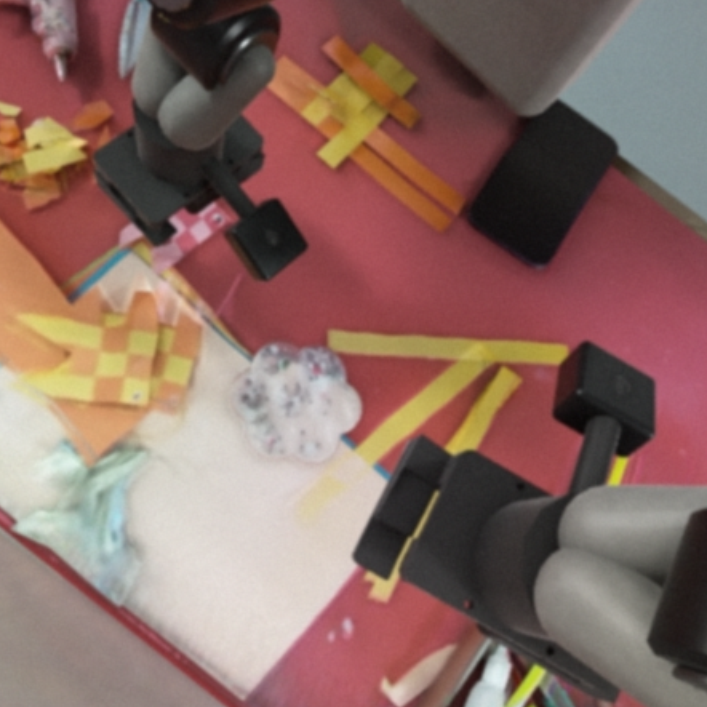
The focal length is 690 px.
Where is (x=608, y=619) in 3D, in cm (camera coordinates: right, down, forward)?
(8.2, 8.6, 22.3)

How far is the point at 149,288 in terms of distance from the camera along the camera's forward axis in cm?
54.2

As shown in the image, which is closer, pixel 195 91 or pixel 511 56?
pixel 195 91

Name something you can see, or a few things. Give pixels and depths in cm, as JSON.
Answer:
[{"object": "black phone", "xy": [503, 211], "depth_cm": 62.6}, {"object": "pale card", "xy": [235, 584], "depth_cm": 49.6}]

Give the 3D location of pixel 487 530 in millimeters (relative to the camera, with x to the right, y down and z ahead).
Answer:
(57, 76, 295)

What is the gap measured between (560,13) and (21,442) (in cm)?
50.3

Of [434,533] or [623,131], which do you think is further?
[623,131]

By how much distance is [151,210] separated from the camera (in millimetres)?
456

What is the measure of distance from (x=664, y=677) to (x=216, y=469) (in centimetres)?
36.6

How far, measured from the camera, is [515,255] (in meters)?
0.619

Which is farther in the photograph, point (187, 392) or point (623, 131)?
point (623, 131)

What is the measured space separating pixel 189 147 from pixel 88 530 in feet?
0.895

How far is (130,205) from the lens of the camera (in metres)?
0.478

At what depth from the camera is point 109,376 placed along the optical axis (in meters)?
0.510

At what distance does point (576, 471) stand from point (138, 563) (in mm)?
326

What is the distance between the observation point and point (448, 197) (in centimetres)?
62.7

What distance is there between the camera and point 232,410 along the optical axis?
0.527 m

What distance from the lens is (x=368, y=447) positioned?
0.548 metres
